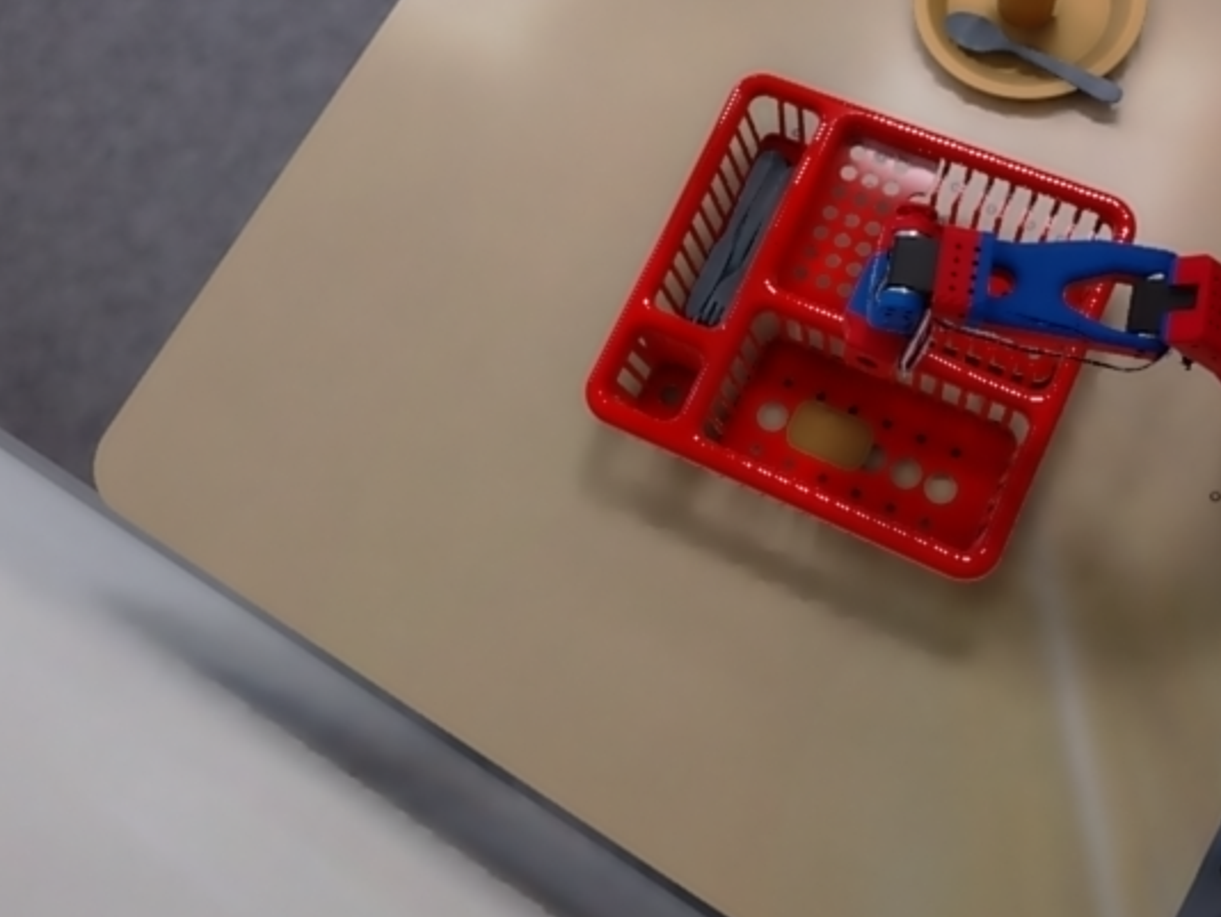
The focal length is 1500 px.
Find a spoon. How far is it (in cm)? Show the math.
Position in the image: (1107, 92)
Opposite edges: (944, 19), (1122, 89)
Span in the image = sqrt((1122 - 944)^2 + (89 - 19)^2) = 191 px
Real span ≈ 13.8 cm
Distance from the camera = focal length * real span / span in the image = 1500 * 13.8 / 191 = 108.4 cm
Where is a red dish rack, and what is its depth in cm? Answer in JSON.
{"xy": [991, 442], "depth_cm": 100.5}
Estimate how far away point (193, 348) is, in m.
1.15
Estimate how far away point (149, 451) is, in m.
1.12
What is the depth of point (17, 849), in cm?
55.6
